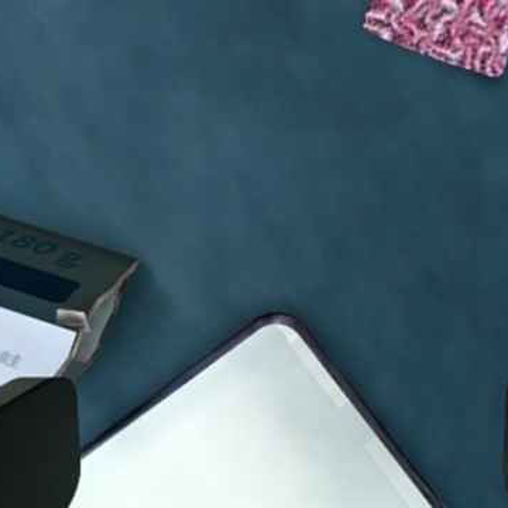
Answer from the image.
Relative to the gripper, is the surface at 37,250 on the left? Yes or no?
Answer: yes
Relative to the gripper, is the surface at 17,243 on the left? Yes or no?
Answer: yes
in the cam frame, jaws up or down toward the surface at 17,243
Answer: up
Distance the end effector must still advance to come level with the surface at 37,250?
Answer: 0.07 m
